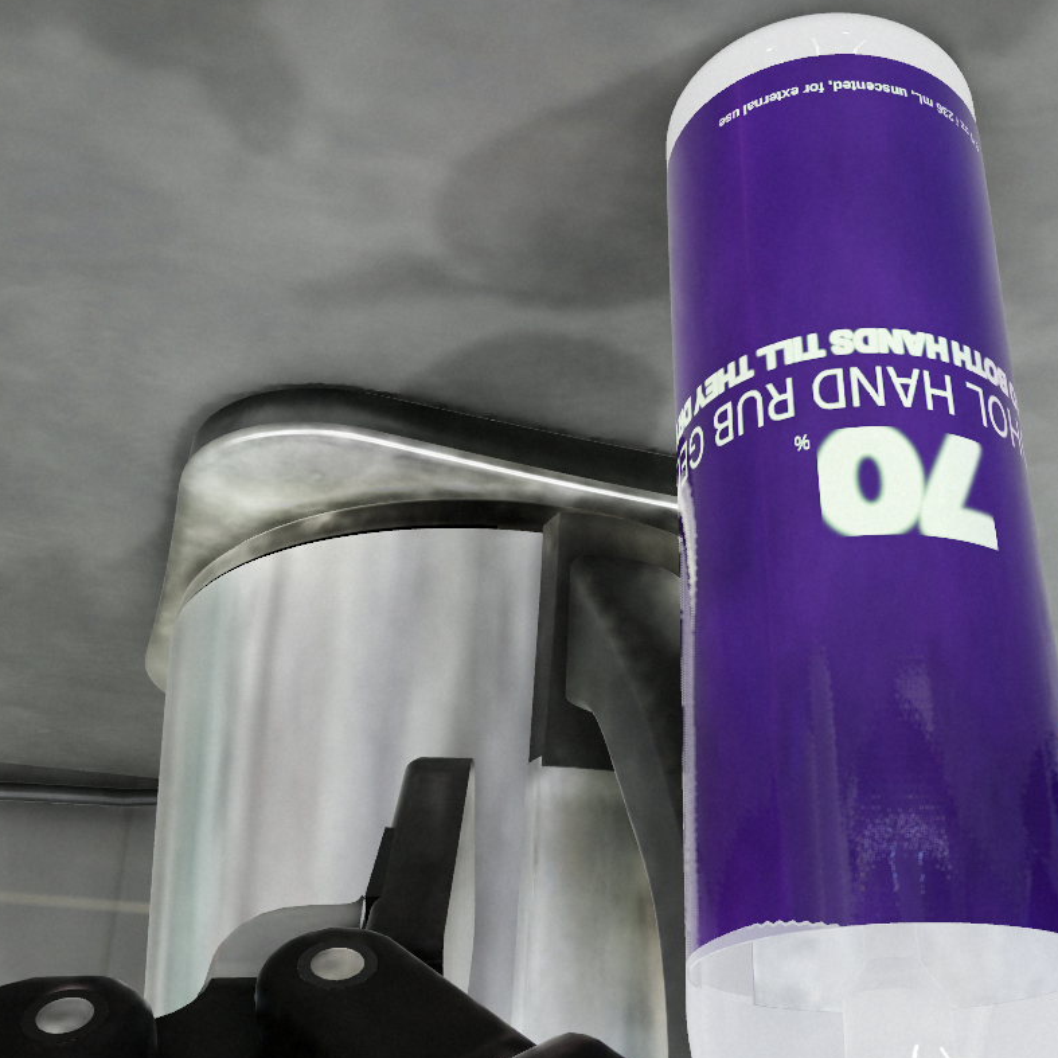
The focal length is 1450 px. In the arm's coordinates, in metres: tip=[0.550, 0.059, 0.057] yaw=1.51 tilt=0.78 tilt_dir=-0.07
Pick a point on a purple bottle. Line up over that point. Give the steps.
Purple bottle: pixel (873, 569)
Spot straight below the gripper: (791, 88)
Error right in the picture ≈ 0.002 m
Error up in the picture ≈ 0.013 m (measured parallel to the ground, though from here the point appears below the landing spot)
Picture right, in the arm's axes = (cos(yaw), sin(yaw)) = (cos(1.51), sin(1.51)) = (0.061, 0.998)
Picture up, in the arm's axes = (-sin(yaw), cos(yaw)) = (-0.998, 0.061)
Move = error right × picture right + error up × picture up = 0.002 × (0.061, 0.998) + 0.013 × (-0.998, 0.061) = (-0.013, 0.003) m
New position = tip + move = (0.550, 0.059) + (-0.013, 0.003) = (0.537, 0.062) m
Distance to move = √((-0.013)² + 0.003²) = 0.013 m
Lined up to begin with (within 0.02 m)? 0.013 < 0.02, so yes
